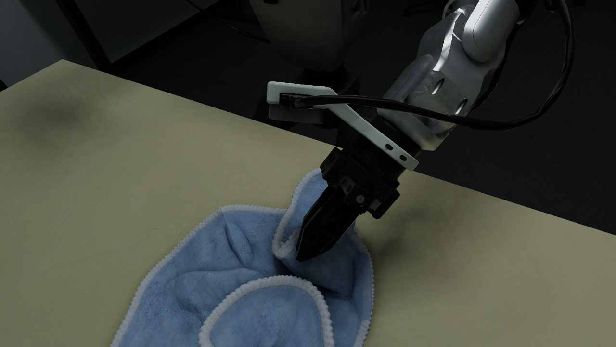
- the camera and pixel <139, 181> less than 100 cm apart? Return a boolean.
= True
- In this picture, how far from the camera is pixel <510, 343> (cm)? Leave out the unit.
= 30.2
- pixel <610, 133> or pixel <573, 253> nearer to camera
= pixel <573, 253>
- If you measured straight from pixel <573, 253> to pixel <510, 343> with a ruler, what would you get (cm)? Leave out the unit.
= 12.6
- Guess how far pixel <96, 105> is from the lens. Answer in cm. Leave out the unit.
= 67.5
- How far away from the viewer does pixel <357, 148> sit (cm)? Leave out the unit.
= 27.6
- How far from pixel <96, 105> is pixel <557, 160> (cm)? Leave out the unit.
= 164.3
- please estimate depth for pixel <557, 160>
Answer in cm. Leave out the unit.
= 142.4
